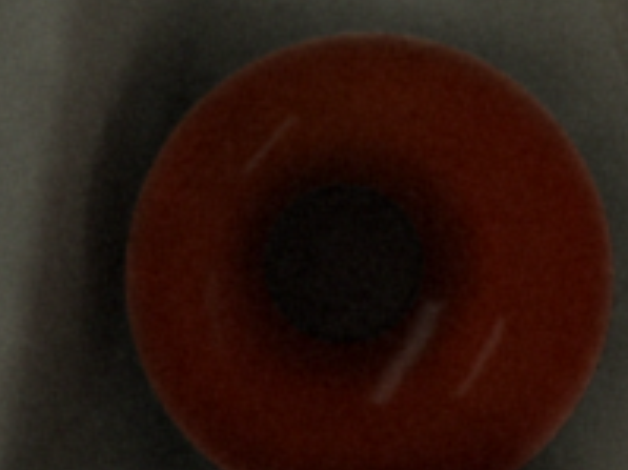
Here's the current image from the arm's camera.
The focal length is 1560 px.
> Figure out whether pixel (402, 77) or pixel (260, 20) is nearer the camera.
In this photo, of pixel (260, 20) and pixel (402, 77), the one closer to the camera is pixel (402, 77).
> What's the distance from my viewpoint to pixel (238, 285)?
The camera sees pixel (238, 285) at a depth of 7.7 in.
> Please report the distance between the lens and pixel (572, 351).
In this image, the depth of pixel (572, 351) is roughly 7.9 in.
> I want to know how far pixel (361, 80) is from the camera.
In camera coordinates, pixel (361, 80) has a depth of 7.9 in.
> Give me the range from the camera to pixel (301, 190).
Looking through the camera, pixel (301, 190) is about 7.7 in away.
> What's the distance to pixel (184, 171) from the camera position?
The depth of pixel (184, 171) is 8.0 in.
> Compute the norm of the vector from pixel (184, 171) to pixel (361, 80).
A straight line from pixel (184, 171) to pixel (361, 80) would be 1.0 in long.
